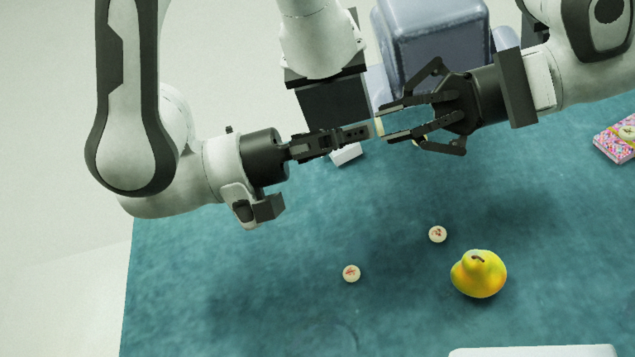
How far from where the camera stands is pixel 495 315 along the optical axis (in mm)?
735

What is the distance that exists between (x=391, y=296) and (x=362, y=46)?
55.6 cm

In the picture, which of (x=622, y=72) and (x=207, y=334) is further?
(x=207, y=334)

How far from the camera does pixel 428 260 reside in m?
0.811

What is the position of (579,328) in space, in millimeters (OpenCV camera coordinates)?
(334, 191, 697)

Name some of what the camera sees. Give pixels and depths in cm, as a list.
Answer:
- pear (481, 268): 69.8 cm

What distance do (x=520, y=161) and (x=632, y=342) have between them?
0.315 m

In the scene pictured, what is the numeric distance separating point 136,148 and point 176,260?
0.393m

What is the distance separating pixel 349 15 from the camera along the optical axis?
1.209m

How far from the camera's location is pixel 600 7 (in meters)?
0.595

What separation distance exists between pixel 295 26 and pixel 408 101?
424 millimetres

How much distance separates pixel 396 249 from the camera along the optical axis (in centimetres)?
83.7

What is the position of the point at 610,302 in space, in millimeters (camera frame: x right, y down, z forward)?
(379, 161, 706)

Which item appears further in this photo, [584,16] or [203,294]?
[203,294]

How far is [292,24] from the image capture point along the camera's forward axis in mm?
1040

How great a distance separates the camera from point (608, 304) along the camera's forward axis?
70.6 cm

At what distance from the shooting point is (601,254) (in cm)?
74.8

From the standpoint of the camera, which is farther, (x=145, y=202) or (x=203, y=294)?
(x=203, y=294)
